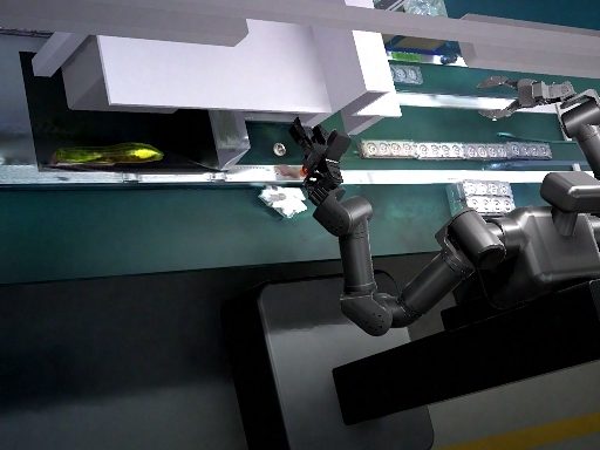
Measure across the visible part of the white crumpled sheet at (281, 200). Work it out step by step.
Physical span: about 7.5 cm
Endpoints: (281, 214), (283, 187)
Span in pixels = sqrt((283 - 281)^2 + (214 - 187)^2) = 27 px
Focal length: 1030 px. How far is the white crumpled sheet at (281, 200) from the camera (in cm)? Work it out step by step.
Depth = focal length * physical span / span in pixels = 1030 * 7.5 / 27 = 286.1 cm
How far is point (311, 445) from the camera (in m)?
3.041
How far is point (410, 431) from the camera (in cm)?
327.6
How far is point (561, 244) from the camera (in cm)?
250.5
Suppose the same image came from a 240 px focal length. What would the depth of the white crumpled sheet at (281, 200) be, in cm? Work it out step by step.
Depth = focal length * physical span / span in pixels = 240 * 7.5 / 27 = 66.7 cm
